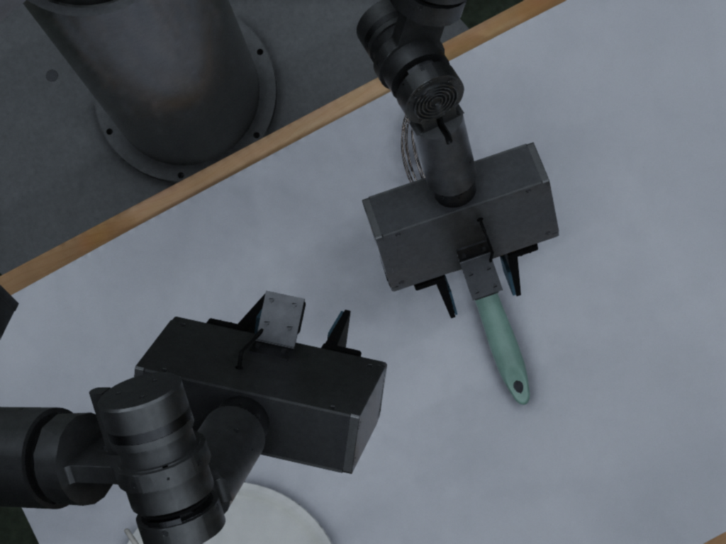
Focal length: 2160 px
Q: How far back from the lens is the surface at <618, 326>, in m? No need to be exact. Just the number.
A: 2.0
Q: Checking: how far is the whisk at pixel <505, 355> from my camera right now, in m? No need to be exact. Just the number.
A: 2.0
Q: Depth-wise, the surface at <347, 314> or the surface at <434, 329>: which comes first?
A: surface at <347, 314>
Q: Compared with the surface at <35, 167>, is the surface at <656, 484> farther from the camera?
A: No.
